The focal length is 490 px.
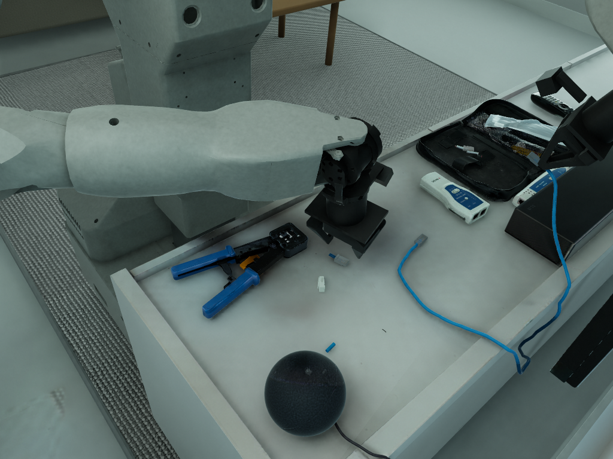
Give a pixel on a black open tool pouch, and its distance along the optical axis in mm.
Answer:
[476,171], 1009 mm

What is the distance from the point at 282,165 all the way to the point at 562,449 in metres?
0.993

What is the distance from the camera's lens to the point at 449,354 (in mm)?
696

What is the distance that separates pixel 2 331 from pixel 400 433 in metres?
1.179

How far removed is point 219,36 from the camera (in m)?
0.771

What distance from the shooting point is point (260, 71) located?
2.469 meters

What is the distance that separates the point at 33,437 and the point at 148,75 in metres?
0.871

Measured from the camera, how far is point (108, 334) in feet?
4.373

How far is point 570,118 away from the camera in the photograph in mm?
711

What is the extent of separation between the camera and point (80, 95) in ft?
7.165

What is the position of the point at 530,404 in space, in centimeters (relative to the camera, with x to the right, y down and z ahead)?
(58.5, 45.7, 128.3)

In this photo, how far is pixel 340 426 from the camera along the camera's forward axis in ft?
1.998

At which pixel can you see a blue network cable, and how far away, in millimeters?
(566, 269), 772 millimeters

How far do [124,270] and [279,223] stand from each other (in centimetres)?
26.9

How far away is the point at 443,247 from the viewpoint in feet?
2.790

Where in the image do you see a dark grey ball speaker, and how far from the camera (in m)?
[295, 401], 0.546 m

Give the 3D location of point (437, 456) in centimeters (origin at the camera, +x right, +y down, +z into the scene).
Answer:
(31.0, 54.1, 116.6)

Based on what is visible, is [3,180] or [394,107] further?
[394,107]

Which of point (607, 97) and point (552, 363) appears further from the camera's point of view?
point (552, 363)

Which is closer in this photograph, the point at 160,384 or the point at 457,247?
the point at 160,384
